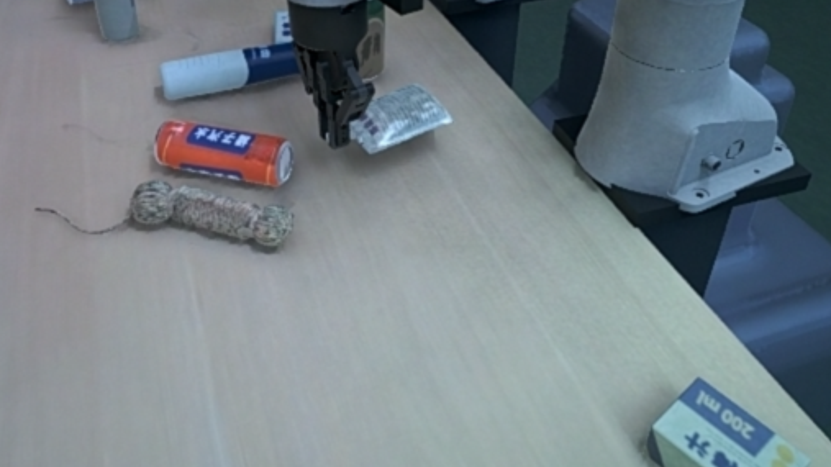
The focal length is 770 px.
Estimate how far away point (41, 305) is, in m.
0.701
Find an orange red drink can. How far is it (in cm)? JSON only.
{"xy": [245, 156], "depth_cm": 80.8}
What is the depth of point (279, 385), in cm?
62.3
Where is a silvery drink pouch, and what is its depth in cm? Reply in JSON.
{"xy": [404, 107], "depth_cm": 82.9}
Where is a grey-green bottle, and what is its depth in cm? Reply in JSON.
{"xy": [115, 0], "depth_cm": 107.7}
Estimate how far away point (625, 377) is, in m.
0.620
